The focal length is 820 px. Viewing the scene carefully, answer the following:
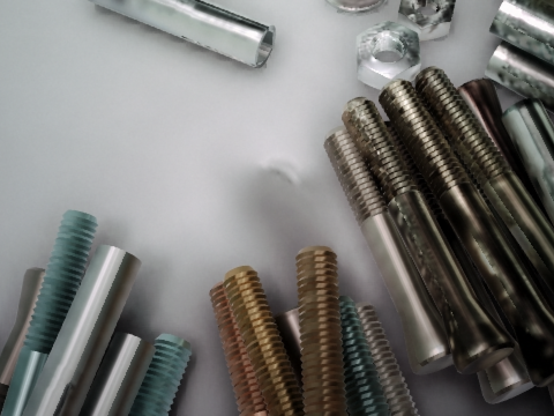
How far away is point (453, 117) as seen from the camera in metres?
0.17

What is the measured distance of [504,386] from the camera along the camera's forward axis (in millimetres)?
147

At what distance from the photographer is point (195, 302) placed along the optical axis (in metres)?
0.17

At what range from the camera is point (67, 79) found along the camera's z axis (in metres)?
0.19

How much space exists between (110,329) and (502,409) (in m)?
0.08

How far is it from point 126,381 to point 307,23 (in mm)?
96

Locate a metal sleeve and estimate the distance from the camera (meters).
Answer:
(534, 126), 0.162 meters

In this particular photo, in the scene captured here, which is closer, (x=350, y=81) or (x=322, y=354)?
(x=322, y=354)

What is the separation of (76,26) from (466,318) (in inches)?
4.67

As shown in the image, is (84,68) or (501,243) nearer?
(501,243)

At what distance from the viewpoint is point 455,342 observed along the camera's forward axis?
14.4 centimetres

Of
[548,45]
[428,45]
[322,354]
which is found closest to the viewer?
[322,354]

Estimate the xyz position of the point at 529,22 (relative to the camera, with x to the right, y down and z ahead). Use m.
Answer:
(0.053, -0.039, 0.170)

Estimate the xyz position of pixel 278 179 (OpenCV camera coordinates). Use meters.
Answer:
(0.000, -0.006, 0.179)

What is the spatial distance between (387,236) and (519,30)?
0.05 meters

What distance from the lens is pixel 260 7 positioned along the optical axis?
0.20 m

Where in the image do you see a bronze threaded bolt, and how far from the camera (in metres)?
(322, 269), 0.146 metres

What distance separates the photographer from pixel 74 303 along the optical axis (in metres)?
0.15

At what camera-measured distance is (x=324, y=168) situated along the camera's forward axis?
180 millimetres
